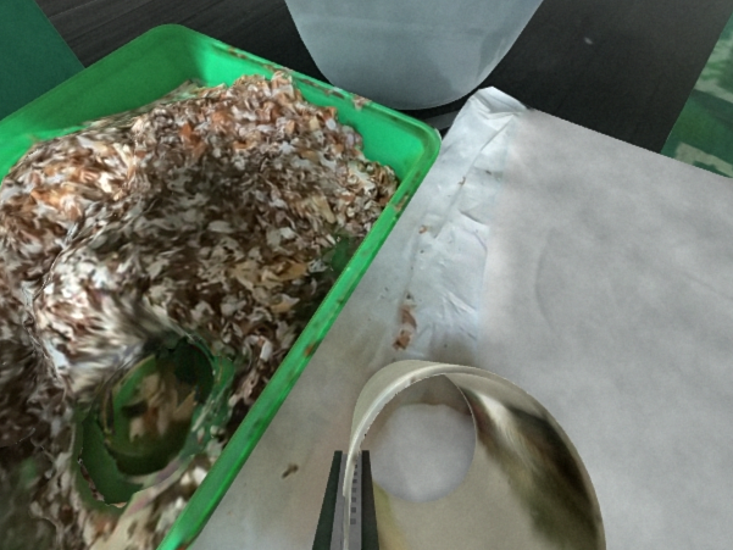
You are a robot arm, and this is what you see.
estimated 3D distance, the spot at (231, 334) to the green tray at (115, 81) ... 0.323 metres
estimated 3D distance, the spot at (194, 123) to the spot at (582, 178) ... 0.403 metres
estimated 3D distance, the spot at (723, 239) to the spot at (534, 278) ... 0.209 metres
estimated 3D distance, the spot at (681, 239) to the spot at (79, 135) ... 0.582 metres
farther-by the green tray at (115, 81) vs the spot at (231, 334) ... 0.065 metres
the spot at (582, 178) distance from viewpoint ... 0.265 metres
deeper object, the spot at (79, 135) vs the spot at (723, 239) ... the spot at (723, 239)
